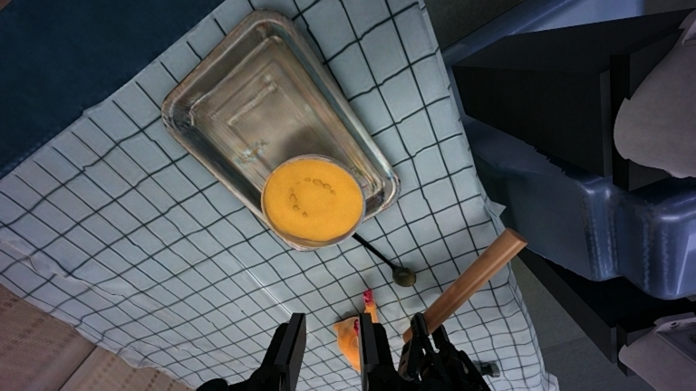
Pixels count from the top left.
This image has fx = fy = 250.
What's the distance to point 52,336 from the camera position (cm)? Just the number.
46.5
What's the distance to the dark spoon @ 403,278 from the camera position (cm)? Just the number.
40.5
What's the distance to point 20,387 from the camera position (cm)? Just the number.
40.3
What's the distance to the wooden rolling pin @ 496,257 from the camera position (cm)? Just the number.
30.6
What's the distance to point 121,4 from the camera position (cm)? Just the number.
23.8
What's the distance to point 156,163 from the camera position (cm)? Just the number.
31.3
